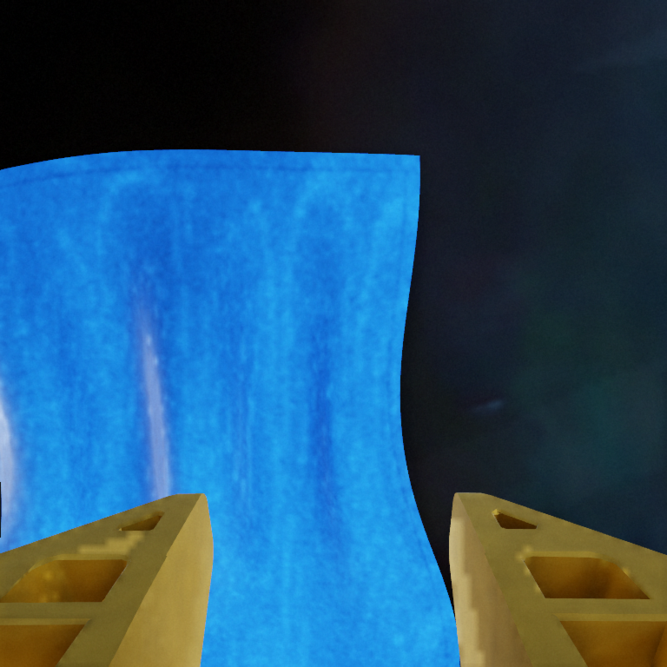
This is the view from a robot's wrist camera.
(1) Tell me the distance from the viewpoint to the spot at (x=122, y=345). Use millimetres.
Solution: roughly 199 millimetres
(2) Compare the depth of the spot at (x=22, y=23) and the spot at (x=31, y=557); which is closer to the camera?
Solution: the spot at (x=31, y=557)
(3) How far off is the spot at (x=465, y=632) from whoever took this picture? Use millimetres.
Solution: roughly 83 millimetres
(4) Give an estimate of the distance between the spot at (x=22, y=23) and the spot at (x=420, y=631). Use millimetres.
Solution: roughly 246 millimetres
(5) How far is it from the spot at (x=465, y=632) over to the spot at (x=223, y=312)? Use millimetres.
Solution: roughly 133 millimetres
